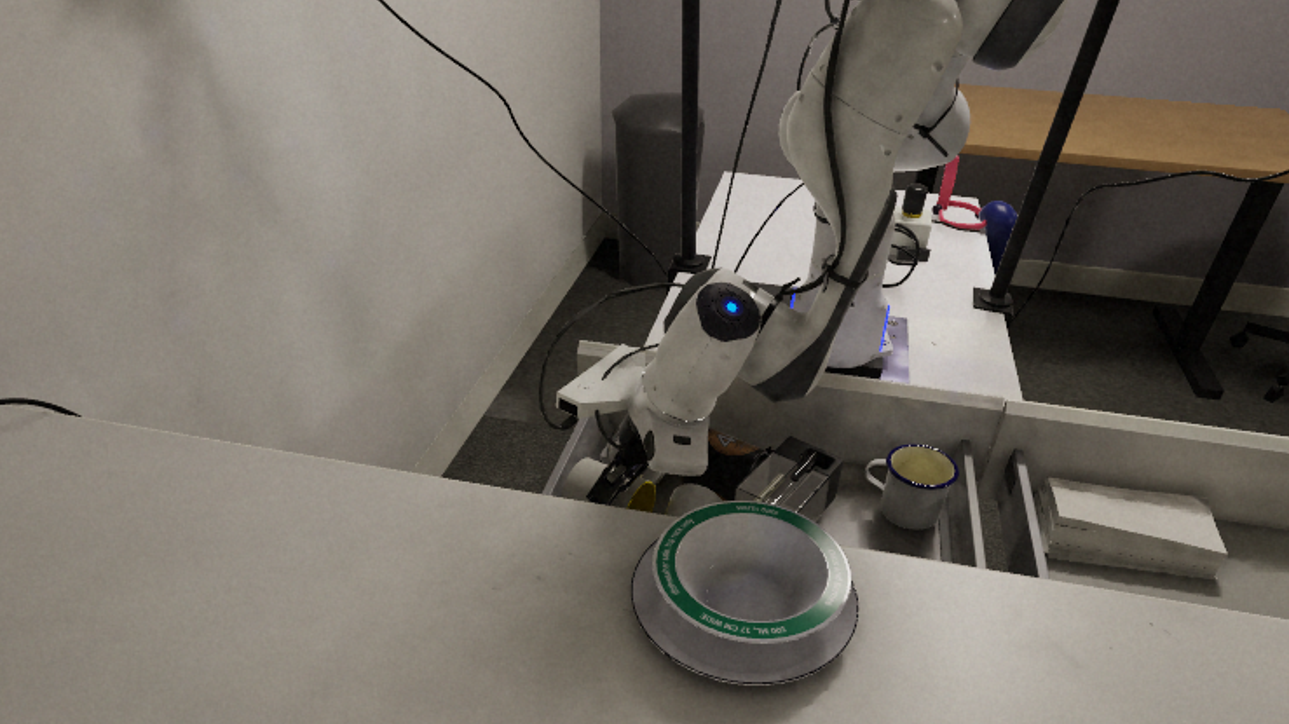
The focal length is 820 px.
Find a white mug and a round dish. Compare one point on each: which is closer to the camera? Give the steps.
White mug: pixel (920, 505), depth ~ 107.1 cm
Round dish: pixel (757, 571), depth ~ 74.9 cm
Compare the depths: 74.9 < 107.1
Answer: round dish
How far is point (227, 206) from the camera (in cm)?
130.7
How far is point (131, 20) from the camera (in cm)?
108.0
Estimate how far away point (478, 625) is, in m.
0.702
